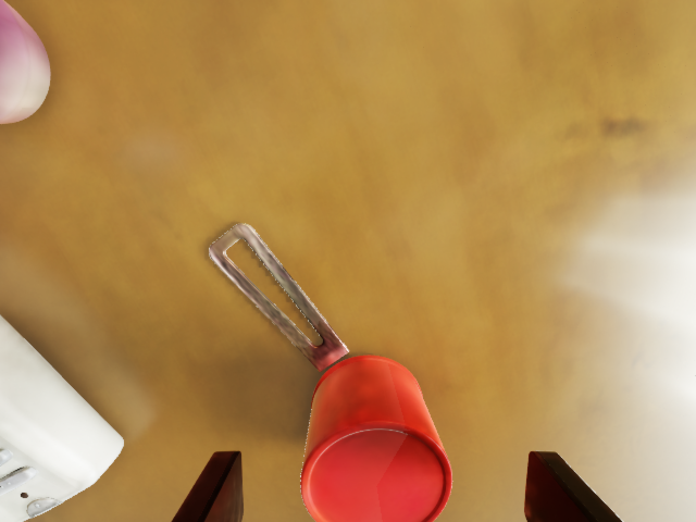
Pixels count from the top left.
closest to lens, the red round container at <369, 405> or the point at <214, 507>	the point at <214, 507>
depth at the point at <47, 64>	89 millimetres
line length the red round container at <369, 405> to the point at <214, 507>	47 millimetres
